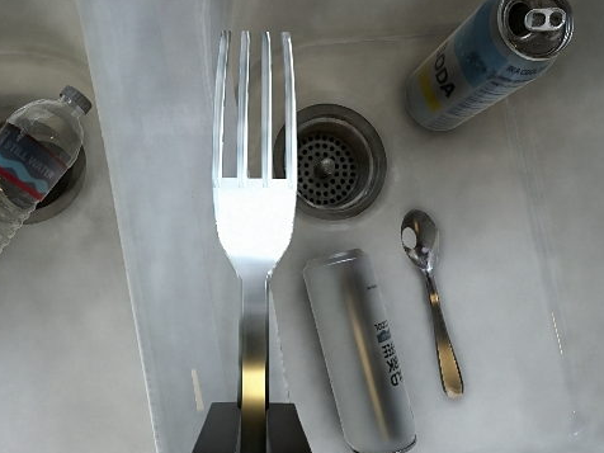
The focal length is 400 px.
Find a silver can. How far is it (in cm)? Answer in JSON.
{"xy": [353, 354], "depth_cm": 30.0}
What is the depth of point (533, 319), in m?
0.382
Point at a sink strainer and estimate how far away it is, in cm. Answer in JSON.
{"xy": [339, 169], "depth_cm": 39.5}
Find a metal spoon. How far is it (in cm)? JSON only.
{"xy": [446, 358], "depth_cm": 36.1}
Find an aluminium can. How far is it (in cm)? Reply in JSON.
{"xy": [513, 52], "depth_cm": 26.5}
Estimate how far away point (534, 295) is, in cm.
38.4
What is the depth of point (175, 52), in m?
0.152
